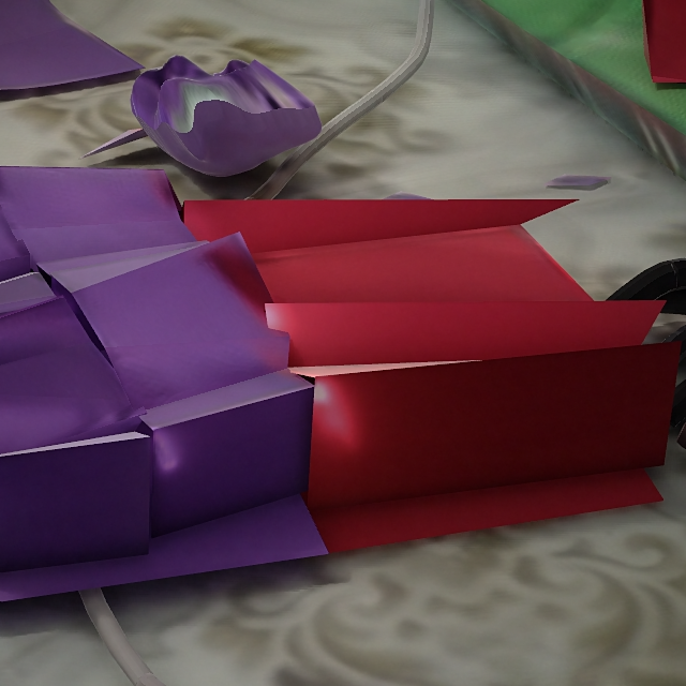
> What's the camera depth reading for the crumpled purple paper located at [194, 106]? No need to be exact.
about 36 inches
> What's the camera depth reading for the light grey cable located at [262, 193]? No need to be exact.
about 36 inches
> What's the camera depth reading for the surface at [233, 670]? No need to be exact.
about 28 inches
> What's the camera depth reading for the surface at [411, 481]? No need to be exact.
about 31 inches
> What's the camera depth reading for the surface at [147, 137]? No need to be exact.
about 38 inches
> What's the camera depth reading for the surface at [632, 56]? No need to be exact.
about 39 inches
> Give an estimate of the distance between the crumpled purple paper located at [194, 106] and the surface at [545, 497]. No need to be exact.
about 8 inches
